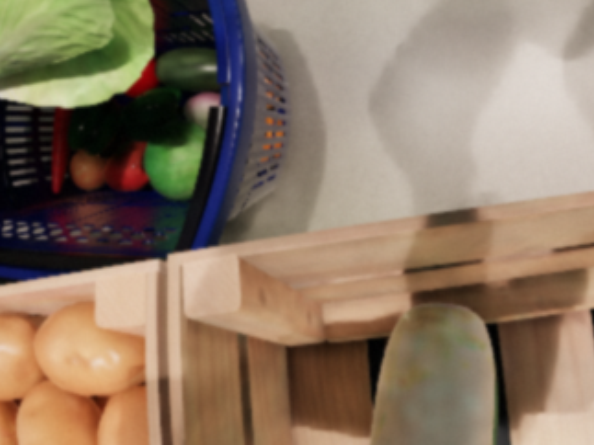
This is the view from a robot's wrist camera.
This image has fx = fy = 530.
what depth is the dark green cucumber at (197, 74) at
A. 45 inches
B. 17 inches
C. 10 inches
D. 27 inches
D
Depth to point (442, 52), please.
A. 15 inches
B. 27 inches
B
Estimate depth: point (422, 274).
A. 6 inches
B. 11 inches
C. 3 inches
B
